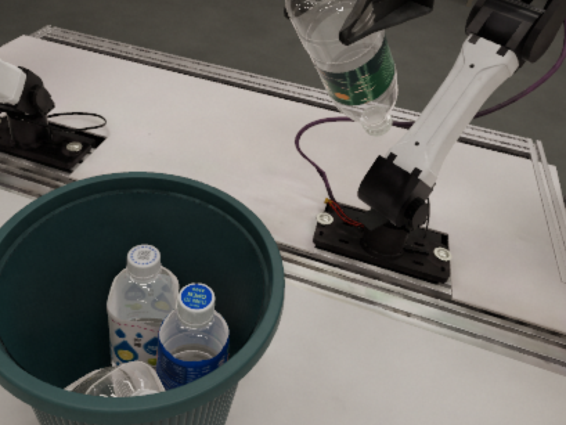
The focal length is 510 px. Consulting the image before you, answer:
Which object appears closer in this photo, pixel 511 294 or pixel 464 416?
pixel 464 416

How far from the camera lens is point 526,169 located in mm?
1039

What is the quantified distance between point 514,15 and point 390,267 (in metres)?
0.37

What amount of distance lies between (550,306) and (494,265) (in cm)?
8.9

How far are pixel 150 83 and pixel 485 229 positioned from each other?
2.360 ft

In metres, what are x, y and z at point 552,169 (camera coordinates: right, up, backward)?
(0.526, 0.088, -1.053)

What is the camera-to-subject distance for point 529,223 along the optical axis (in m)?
0.91

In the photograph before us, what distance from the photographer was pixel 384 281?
0.79m

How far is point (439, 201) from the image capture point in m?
0.92

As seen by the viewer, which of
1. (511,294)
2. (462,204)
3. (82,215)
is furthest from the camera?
(462,204)

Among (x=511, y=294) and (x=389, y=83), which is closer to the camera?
(x=389, y=83)

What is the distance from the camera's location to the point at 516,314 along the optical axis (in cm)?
75.1

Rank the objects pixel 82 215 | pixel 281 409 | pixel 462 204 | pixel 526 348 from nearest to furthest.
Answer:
pixel 82 215 < pixel 281 409 < pixel 526 348 < pixel 462 204

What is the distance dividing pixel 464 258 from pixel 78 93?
78.7cm

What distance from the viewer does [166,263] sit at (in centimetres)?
52.3

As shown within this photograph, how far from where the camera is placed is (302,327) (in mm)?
678

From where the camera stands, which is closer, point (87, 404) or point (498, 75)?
point (87, 404)

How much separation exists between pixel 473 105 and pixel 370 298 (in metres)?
0.29

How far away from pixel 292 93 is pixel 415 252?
51.5 centimetres

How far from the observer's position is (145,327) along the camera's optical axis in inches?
18.65

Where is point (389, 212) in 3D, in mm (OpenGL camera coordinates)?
(138, 2, -689)

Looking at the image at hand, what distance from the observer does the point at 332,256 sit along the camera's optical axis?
2.568 feet

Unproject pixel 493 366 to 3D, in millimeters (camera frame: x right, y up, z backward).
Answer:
(258, -188, -683)
